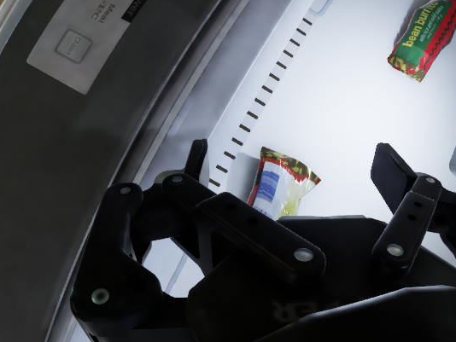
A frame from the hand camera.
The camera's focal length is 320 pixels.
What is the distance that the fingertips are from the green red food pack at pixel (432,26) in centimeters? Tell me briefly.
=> My estimate: 32.2 centimeters.
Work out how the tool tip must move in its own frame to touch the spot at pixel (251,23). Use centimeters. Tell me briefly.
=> 1.8 centimeters to the left, 6.1 centimeters up and 7.2 centimeters forward, gripper frame.
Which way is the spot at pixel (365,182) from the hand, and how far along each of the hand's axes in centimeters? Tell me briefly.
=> The fingertips need to go 12.5 centimeters to the right, 12.3 centimeters down and 16.1 centimeters forward.
